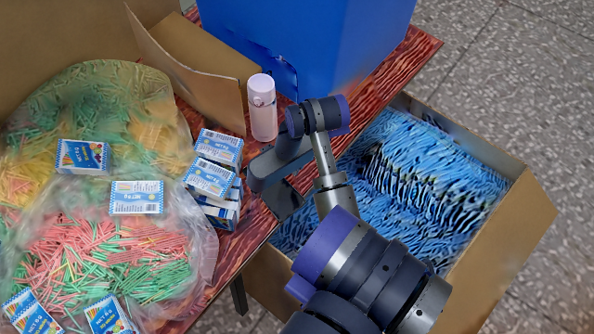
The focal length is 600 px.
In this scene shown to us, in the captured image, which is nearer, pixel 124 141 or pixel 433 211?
pixel 124 141

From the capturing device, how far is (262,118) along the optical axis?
1.381m

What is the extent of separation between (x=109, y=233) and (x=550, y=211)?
1095 mm

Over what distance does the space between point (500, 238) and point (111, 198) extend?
92.0cm

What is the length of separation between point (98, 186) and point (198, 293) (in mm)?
309

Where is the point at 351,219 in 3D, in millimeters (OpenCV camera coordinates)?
(60, 58, 665)

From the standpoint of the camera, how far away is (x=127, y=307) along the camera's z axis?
123.6 cm

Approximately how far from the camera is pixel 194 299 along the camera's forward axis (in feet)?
4.064

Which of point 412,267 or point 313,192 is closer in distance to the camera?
point 412,267

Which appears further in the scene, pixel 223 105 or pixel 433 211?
pixel 433 211

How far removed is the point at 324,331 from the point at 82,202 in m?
0.804

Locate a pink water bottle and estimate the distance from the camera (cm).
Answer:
(268, 120), 139.2 cm

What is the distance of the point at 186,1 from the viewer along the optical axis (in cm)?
253.3

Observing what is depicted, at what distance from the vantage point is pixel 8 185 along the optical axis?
1.254 meters

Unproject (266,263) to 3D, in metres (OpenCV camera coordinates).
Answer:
(-0.076, 0.244, 1.526)

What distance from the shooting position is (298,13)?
1.247 meters

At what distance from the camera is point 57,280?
1.240 meters

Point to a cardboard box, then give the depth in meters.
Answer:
(214, 94), 1.341 meters

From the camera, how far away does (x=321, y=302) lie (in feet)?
2.051
